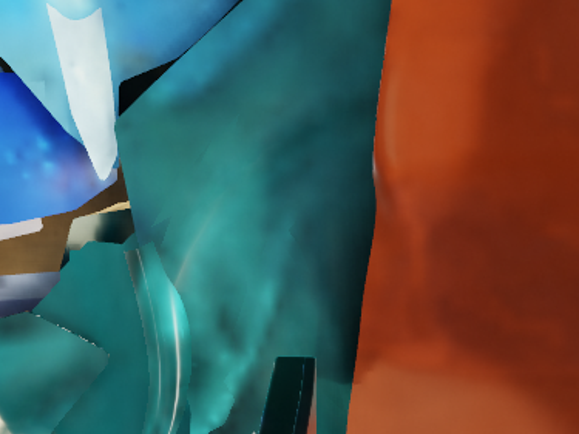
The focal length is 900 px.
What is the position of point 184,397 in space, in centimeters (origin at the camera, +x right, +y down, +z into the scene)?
(-2.2, 3.8, 19.0)

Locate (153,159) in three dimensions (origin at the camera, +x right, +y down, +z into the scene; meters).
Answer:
(-0.028, -0.011, 0.192)

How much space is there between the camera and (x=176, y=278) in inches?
7.55

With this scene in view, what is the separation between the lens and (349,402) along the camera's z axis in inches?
7.04

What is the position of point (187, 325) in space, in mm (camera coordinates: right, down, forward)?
(-22, 23, 192)

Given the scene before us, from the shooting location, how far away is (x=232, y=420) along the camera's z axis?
0.613 ft

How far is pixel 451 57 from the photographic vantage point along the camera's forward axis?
0.462ft

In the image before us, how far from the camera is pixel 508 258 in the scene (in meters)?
0.15

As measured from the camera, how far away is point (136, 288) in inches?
7.68

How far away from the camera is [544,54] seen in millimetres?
140

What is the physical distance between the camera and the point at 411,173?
147 millimetres

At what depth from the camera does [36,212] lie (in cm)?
21.2
